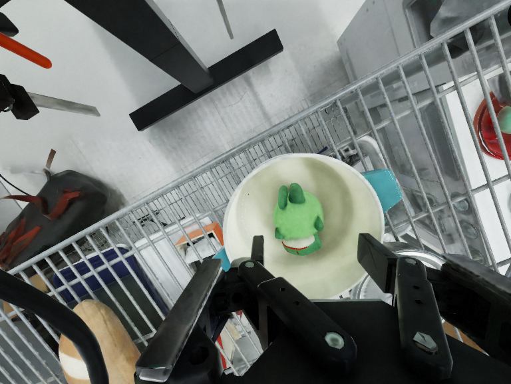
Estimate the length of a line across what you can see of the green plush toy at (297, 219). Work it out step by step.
Physical span ≈ 4.7 cm
Endpoints: (272, 219), (324, 219)
Apparent span = 324 - 272 = 52 px
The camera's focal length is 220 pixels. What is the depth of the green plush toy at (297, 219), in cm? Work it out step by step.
Depth = focal length × physical span / apparent span = 220 × 4.7 / 52 = 19.9 cm
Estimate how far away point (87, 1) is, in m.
0.291
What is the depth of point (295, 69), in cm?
86.2
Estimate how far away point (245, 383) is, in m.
0.062
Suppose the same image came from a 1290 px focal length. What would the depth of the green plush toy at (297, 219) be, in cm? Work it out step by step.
Depth = focal length × physical span / apparent span = 1290 × 4.7 / 52 = 116.6 cm
